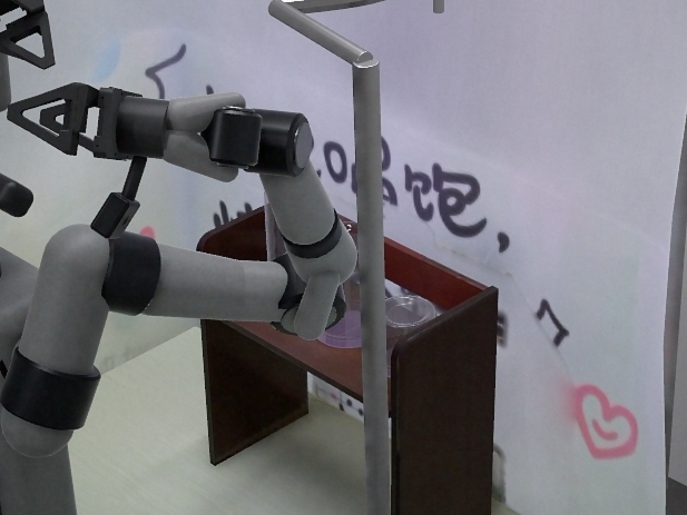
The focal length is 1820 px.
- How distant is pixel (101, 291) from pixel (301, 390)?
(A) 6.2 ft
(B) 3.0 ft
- B
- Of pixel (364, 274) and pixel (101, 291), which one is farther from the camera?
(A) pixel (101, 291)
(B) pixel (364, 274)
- A
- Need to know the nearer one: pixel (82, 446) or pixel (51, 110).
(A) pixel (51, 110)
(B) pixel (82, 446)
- A
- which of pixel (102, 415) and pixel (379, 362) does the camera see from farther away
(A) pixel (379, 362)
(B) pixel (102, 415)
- B
